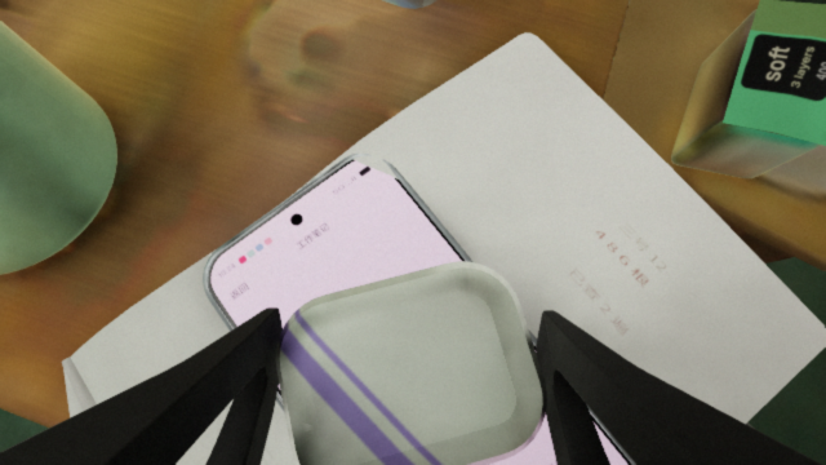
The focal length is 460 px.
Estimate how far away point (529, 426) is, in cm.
10.1
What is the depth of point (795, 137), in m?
0.307
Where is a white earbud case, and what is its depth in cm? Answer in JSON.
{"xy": [400, 368], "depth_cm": 10.2}
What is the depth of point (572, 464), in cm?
9.5
